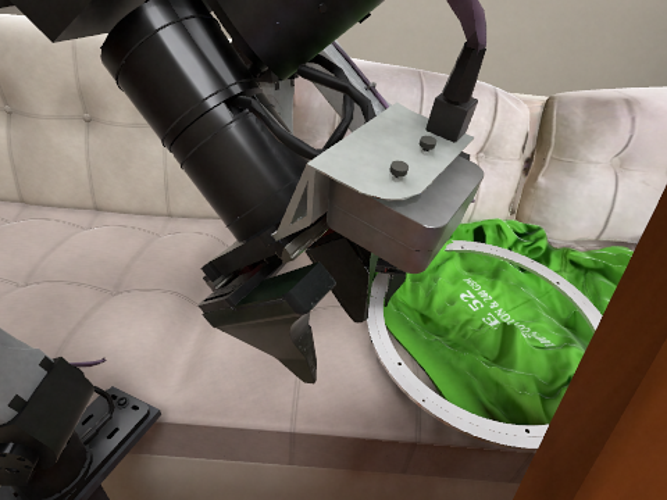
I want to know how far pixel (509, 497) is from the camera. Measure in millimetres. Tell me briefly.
I'd estimate 633 millimetres.
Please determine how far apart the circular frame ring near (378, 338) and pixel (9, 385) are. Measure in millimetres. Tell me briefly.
Close to 429 millimetres.
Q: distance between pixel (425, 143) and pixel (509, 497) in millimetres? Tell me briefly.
Around 744 millimetres.
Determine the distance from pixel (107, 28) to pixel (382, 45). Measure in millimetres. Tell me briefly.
approx 1827 millimetres
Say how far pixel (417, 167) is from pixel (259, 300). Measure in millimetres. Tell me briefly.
I get 84 millimetres.
